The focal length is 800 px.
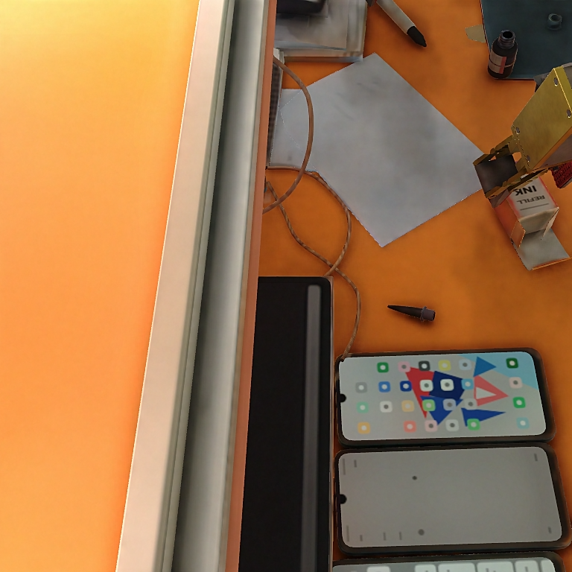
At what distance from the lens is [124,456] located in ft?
1.050

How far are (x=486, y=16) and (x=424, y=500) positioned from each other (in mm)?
557

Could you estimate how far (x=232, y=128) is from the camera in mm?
410

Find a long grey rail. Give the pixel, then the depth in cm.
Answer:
(187, 236), 35.5 cm

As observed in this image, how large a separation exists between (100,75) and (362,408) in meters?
0.339

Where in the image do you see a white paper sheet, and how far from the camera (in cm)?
(389, 184), 77.3 cm

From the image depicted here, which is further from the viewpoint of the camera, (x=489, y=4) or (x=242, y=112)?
(x=489, y=4)

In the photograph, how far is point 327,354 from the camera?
2.052ft

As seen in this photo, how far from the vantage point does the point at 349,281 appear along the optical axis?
71.5cm

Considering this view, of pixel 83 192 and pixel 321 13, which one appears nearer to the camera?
pixel 83 192

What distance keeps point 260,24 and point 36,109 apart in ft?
0.436

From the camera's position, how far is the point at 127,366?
13.46 inches

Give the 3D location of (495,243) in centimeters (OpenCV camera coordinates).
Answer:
(19.3, -3.9, 73.3)

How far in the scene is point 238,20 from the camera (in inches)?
17.87

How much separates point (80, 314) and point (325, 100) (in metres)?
0.535

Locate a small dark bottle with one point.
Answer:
(497, 69)

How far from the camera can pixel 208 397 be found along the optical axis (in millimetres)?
331

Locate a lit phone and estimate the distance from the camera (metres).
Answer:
[403, 411], 0.640 metres

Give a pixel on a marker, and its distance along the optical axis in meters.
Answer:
(408, 24), 0.870 meters

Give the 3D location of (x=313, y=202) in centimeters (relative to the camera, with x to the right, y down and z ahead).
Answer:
(2.6, -8.1, 76.8)

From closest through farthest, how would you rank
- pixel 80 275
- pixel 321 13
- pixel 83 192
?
pixel 80 275 < pixel 83 192 < pixel 321 13

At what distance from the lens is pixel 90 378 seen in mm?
340
